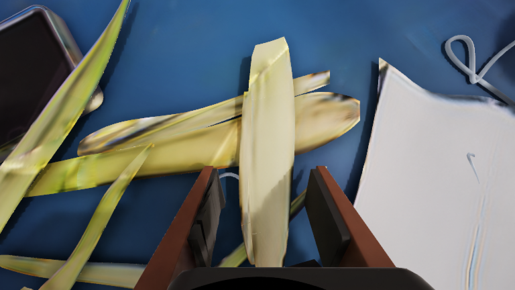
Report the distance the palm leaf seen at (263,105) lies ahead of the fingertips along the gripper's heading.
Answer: 1.2 inches.
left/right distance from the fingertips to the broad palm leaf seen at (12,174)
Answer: Left by 5.8 inches.
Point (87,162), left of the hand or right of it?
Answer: Left.
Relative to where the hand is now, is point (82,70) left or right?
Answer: Left.
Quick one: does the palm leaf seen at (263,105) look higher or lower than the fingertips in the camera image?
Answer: Higher.
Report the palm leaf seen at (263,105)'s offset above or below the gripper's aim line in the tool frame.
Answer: Up by 1.4 inches.
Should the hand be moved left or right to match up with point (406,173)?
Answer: Right.
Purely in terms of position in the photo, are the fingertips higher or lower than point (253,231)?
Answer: Higher.
